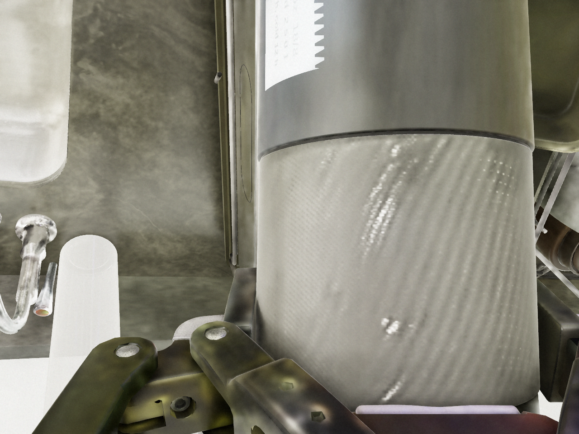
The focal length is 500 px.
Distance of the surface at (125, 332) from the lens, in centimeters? 52.2 centimeters
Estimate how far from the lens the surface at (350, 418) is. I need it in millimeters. 79 millimeters
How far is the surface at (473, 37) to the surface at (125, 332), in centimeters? 49.0 centimeters
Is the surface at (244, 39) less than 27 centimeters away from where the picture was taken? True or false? false
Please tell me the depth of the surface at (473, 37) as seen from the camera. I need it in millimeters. 109 millimeters
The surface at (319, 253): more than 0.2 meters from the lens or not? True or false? false
